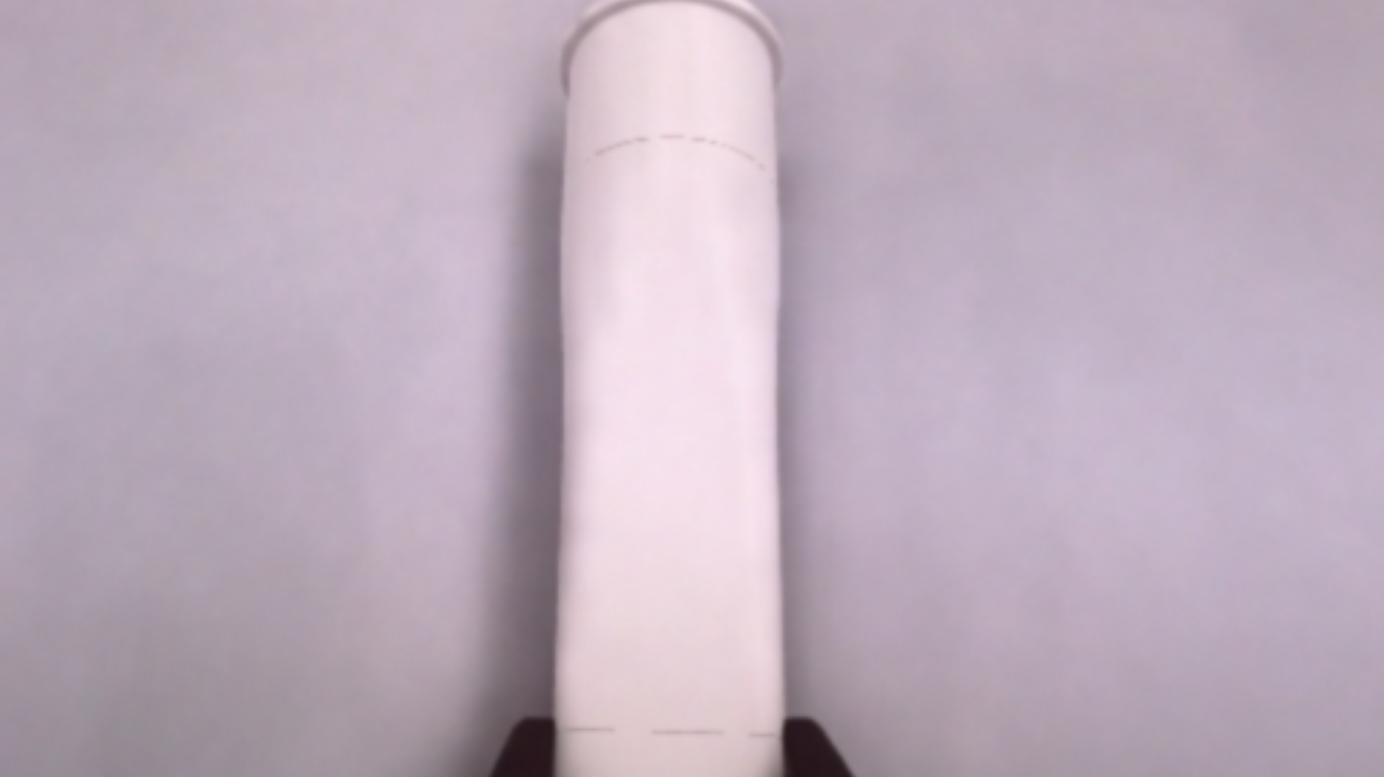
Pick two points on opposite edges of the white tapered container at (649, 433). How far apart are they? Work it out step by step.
Real span ≈ 1.9 cm
Edge pixels: (564, 433), (776, 433)
Apparent span = 776 − 564 = 212 px
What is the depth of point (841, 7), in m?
0.156
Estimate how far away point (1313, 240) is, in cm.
13.6
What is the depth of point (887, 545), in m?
0.117
